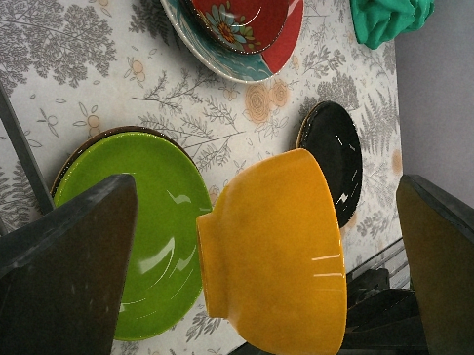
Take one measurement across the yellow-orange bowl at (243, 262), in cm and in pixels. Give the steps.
Actual size ≈ 6.8 cm
Edge pixels: (200, 267), (342, 249)
Apparent size = sqrt((342 - 200)^2 + (267 - 249)^2) = 143 px
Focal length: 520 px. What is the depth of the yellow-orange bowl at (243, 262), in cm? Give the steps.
Distance = focal length * actual size / apparent size = 520 * 6.8 / 143 = 24.7 cm
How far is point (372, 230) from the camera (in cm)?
76.1
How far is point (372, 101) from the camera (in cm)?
75.7
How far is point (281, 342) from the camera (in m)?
0.244
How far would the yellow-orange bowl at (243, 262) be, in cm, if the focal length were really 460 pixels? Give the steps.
Distance = focal length * actual size / apparent size = 460 * 6.8 / 143 = 21.9 cm
